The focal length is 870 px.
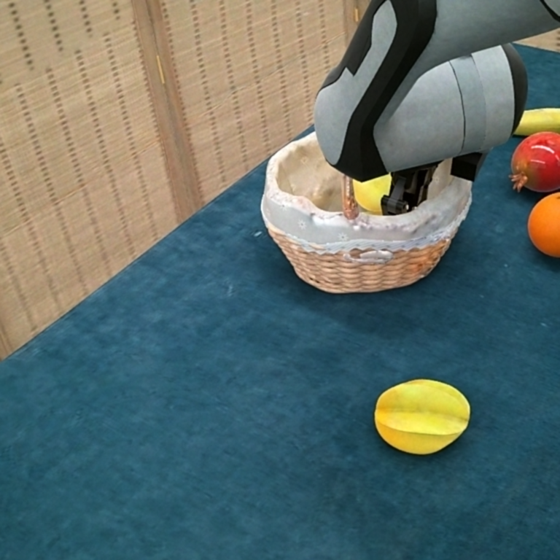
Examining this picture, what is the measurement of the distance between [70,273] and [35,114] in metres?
0.339

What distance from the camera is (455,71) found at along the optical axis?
717 millimetres

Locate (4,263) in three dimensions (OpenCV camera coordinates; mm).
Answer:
(-511, -30, 1614)

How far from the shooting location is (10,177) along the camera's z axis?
155.3cm

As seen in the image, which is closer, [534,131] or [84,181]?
[534,131]

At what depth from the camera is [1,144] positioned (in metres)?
1.516

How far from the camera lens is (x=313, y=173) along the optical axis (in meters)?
1.053

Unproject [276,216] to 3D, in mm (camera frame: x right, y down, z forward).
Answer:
(-4, -71, 967)

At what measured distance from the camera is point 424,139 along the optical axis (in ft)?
2.373

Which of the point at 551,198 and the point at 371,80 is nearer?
the point at 371,80

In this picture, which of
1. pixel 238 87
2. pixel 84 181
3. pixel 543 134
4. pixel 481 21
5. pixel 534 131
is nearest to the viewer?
pixel 481 21

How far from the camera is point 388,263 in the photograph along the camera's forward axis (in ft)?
3.131

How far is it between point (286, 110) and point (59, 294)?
64.8cm

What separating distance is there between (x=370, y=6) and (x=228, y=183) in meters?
1.323

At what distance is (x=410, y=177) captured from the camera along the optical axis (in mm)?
920

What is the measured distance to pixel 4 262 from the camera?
5.292ft

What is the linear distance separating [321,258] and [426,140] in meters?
0.265
